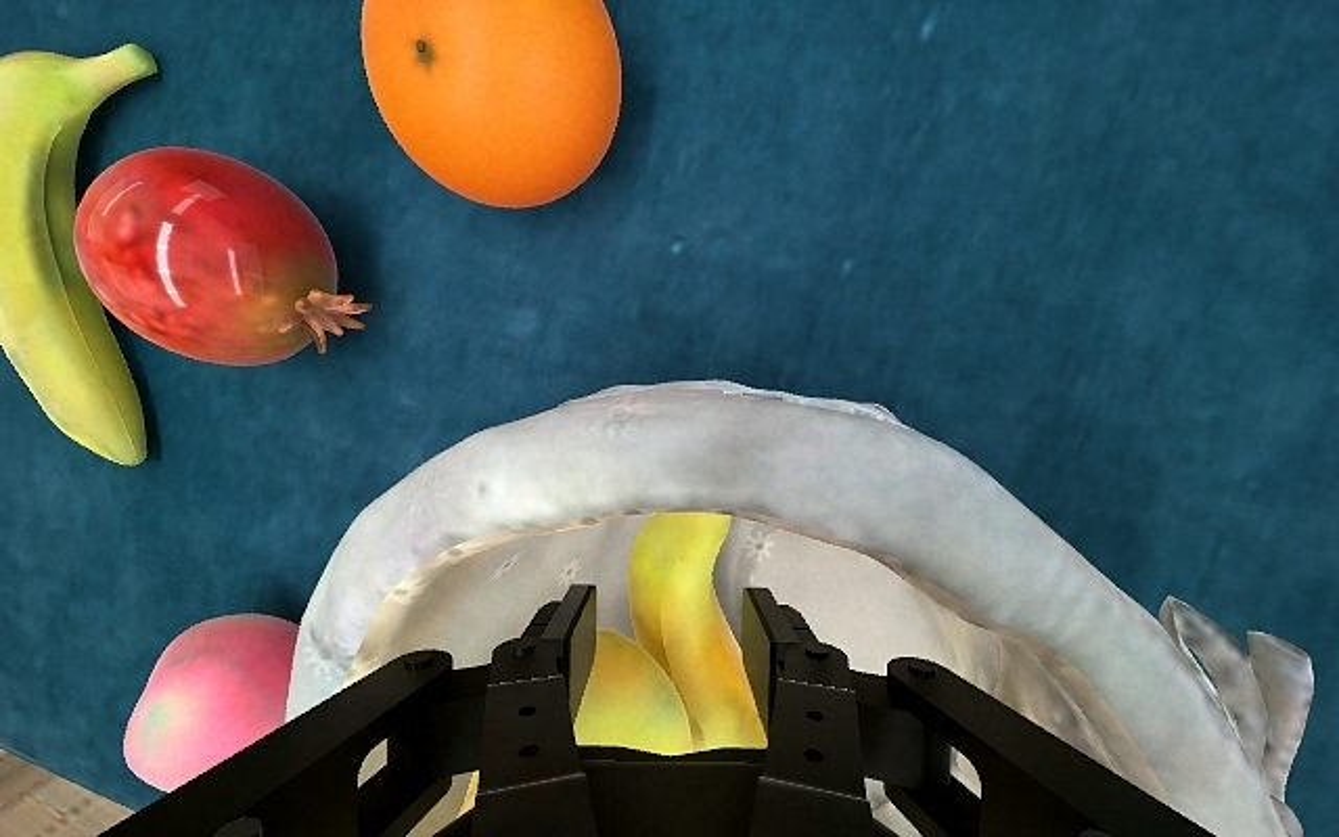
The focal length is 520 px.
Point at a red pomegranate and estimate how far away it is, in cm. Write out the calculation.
Position in the image: (224, 239)
Edge pixels: (177, 353), (267, 173)
Span in pixels = √((267 - 177)² + (353 - 173)²) = 201 px
Physical span ≈ 7.3 cm
Distance = focal length · physical span / span in pixels = 520 · 7.3 / 201 = 18.9 cm
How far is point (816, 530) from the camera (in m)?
0.08
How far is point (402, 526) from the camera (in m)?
0.10
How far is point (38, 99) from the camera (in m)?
0.23
